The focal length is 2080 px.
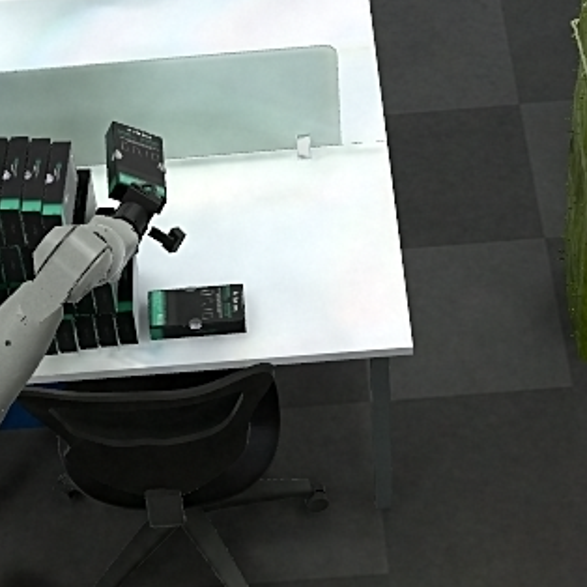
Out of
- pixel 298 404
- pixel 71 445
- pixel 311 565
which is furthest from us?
pixel 298 404

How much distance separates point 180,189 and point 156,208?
76.8cm

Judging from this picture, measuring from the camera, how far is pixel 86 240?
10.865 ft

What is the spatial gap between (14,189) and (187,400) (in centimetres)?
53.9

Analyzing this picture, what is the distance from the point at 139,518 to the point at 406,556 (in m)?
0.640

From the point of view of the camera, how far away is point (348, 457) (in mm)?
5016

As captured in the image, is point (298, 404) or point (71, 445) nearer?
point (71, 445)

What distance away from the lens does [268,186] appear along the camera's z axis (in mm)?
4620

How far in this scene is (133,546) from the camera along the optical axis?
4.724 meters

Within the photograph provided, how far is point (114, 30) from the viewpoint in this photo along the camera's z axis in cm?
498.6

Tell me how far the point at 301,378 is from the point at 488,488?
56.4cm

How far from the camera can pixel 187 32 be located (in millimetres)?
4968

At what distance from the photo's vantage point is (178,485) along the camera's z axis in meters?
4.328

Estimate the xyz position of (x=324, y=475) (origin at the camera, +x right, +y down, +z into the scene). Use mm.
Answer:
(74, 436, 4983)

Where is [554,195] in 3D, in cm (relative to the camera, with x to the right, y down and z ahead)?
(69.0, -25.9, 555.2)

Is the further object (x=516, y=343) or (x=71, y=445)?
(x=516, y=343)

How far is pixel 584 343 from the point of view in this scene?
5.128 meters
